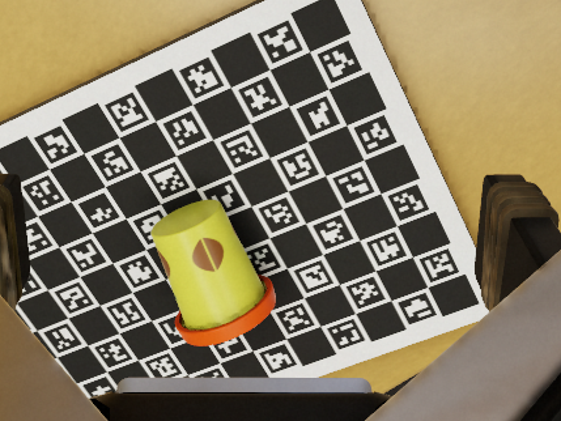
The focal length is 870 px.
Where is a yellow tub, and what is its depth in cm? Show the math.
Position in the image: (215, 285)
Edge pixels: (176, 210), (231, 320)
Size in pixels = sqrt((231 - 176)**2 + (320 - 210)**2) = 123 px
True size ~ 5.9 cm
Distance = focal length * true size / size in pixels = 870 * 5.9 / 123 = 41.7 cm
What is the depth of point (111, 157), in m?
0.419
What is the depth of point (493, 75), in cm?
39.8
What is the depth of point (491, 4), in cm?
38.3
